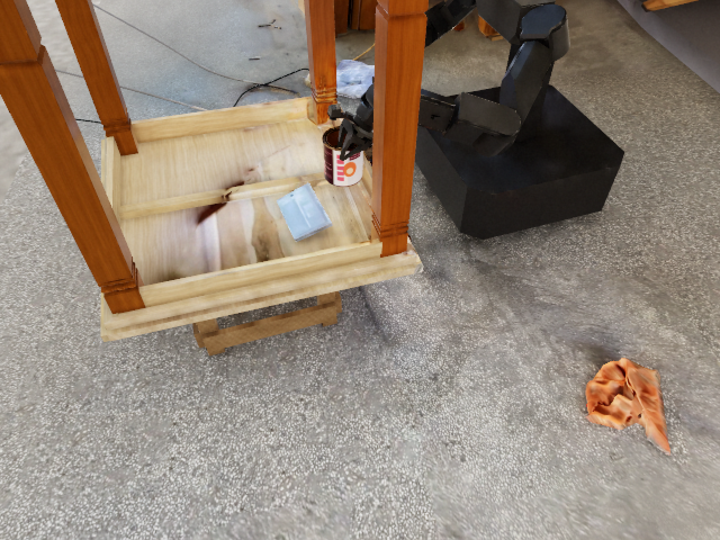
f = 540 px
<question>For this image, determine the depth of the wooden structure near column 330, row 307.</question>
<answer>~164 cm.</answer>
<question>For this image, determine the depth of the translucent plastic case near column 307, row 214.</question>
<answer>~146 cm.</answer>
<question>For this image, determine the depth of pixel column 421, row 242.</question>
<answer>~198 cm.</answer>
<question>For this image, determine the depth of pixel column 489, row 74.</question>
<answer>~278 cm.</answer>
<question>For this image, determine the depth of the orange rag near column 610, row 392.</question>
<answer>~155 cm.</answer>
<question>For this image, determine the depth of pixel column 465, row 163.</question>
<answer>~187 cm.</answer>
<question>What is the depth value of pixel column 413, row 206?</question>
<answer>~211 cm.</answer>
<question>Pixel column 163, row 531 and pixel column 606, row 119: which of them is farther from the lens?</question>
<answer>Pixel column 606, row 119.</answer>
